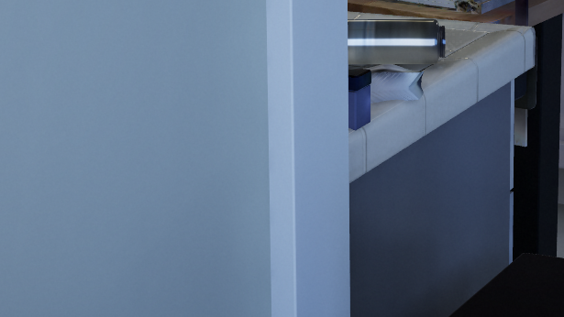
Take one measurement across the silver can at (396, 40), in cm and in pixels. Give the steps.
Actual size: about 5.0 cm
Opposite edges: (396, 19), (396, 63)
Apparent size = 63 - 19 = 44 px
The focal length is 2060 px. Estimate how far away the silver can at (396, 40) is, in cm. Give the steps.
Depth = focal length * actual size / apparent size = 2060 * 5.0 / 44 = 234.1 cm
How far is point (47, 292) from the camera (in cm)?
152.9
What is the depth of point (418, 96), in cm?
217.3
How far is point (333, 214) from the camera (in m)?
1.918
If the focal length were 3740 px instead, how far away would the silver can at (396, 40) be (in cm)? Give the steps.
Depth = focal length * actual size / apparent size = 3740 * 5.0 / 44 = 425.0 cm
